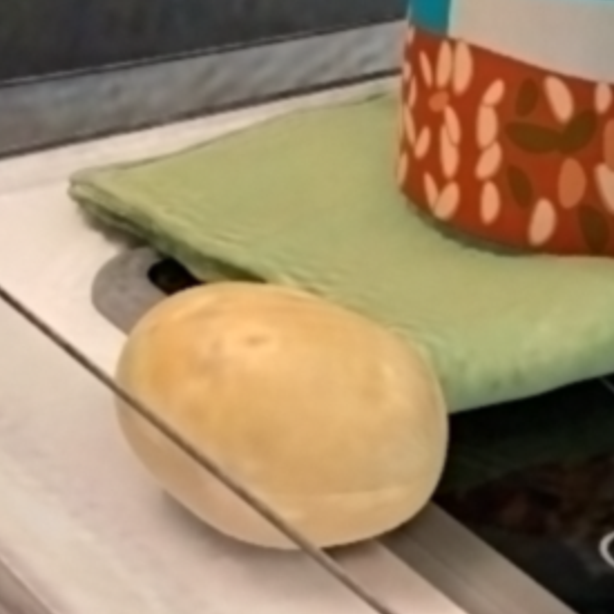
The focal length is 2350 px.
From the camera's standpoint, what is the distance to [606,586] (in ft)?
0.997

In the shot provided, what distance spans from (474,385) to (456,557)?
1.35 inches

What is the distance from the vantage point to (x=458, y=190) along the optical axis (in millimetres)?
370

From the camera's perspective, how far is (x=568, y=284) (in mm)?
351

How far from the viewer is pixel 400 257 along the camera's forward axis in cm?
36.8

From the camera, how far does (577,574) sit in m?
0.306

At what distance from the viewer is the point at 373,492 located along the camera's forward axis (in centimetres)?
29.8

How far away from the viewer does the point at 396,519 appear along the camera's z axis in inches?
11.93

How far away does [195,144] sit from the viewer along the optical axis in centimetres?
41.8

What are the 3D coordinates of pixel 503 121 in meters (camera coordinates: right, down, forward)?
(0.030, -0.028, 0.361)

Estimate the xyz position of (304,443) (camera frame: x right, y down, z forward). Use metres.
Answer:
(0.000, 0.017, 0.295)

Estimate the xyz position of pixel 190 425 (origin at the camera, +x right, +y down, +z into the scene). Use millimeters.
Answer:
(-15, 15, 300)

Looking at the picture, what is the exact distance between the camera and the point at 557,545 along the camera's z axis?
31.2 centimetres
